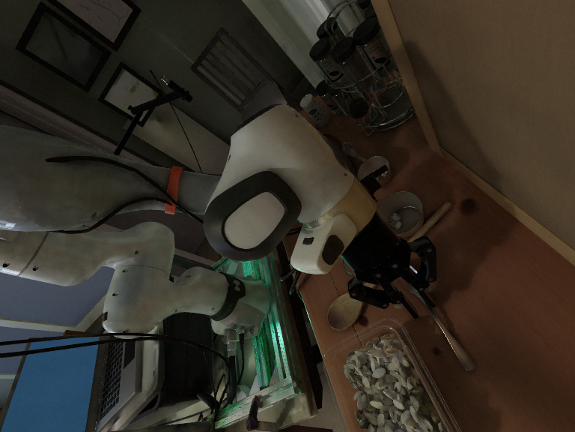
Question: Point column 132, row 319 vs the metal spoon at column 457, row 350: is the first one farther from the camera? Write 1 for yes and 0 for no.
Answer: 1

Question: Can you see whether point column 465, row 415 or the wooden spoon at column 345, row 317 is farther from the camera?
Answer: wooden spoon at column 345, row 317

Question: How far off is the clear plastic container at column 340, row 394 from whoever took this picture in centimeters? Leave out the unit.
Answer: 40.1

